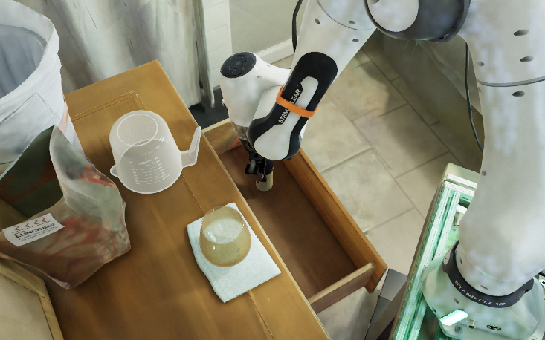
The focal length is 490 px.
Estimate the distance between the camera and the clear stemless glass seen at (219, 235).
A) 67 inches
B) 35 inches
B
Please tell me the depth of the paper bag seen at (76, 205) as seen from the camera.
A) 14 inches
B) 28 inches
B
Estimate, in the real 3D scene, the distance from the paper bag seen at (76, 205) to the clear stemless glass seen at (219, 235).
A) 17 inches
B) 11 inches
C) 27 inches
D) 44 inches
B
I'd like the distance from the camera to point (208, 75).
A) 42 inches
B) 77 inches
B
